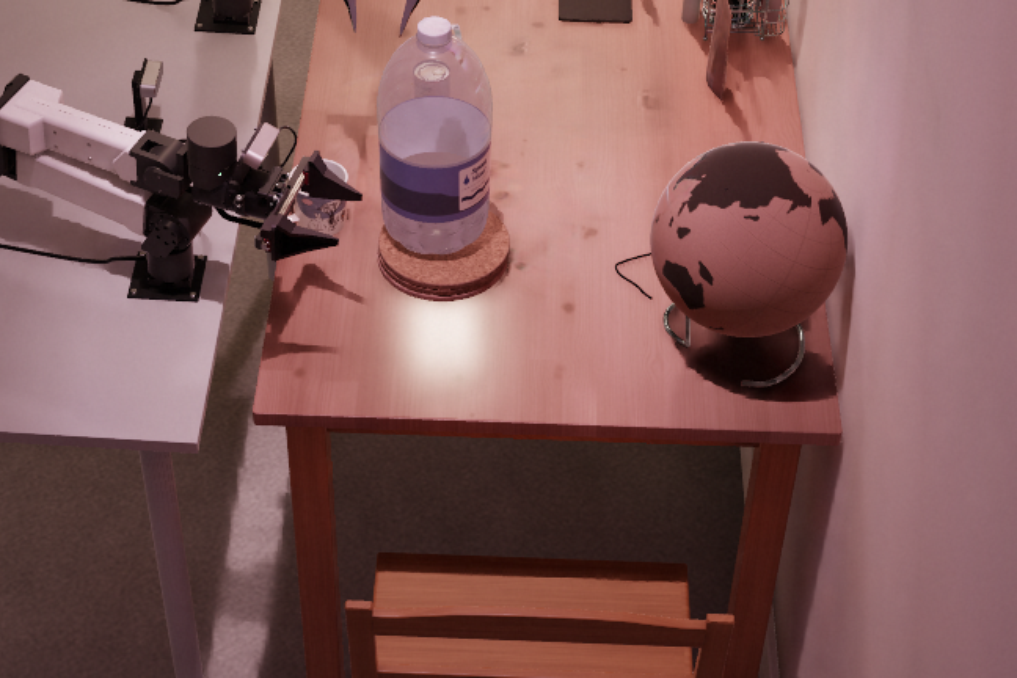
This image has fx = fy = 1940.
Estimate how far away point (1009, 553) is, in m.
1.63
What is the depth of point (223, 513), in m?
3.31
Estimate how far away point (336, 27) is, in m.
3.06
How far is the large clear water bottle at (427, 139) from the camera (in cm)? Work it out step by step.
Physical size ≈ 14.6 cm
Edge pixels: (378, 139), (490, 139)
Size in pixels = 490 − 378 = 112 px
Depth = focal length × physical size / size in pixels = 1940 × 14.6 / 112 = 252.9 cm
